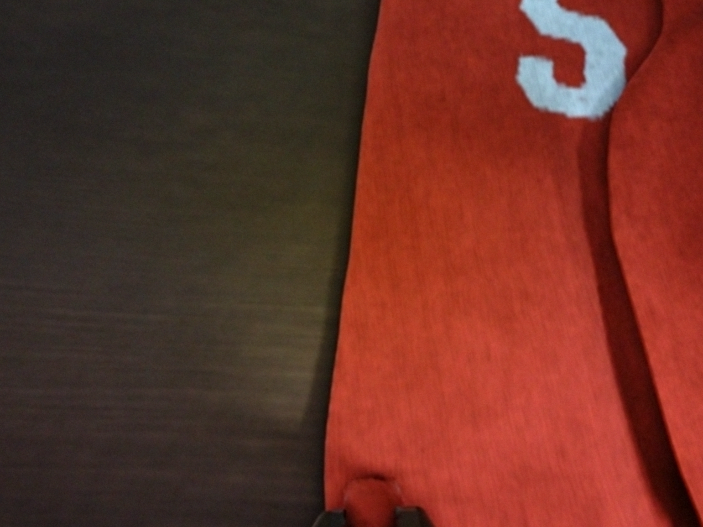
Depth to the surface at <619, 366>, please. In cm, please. It's about 11.5 centimetres away.
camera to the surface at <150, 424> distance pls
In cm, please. 10.6 centimetres or so.
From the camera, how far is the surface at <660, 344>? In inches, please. It's 4.3 inches away.
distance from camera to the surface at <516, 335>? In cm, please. Roughly 11.1 centimetres.
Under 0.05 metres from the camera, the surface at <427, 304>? no
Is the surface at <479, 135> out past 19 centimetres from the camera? no
